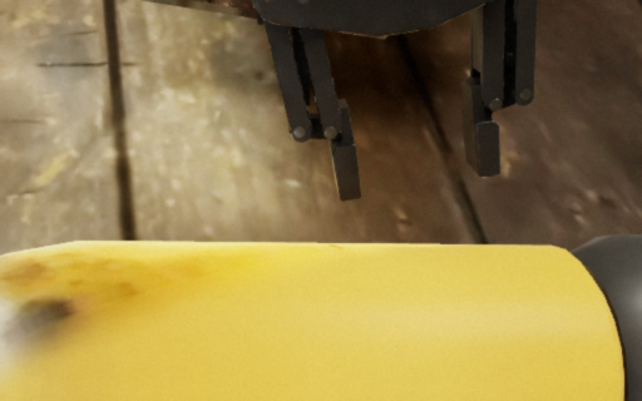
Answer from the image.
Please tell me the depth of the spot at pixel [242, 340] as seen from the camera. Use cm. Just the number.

18.8

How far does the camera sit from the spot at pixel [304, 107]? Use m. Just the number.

0.222

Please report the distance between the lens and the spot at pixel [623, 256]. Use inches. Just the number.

8.9

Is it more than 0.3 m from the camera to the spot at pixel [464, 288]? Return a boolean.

False

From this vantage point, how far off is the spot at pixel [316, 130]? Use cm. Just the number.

23.0

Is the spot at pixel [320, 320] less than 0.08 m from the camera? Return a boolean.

False

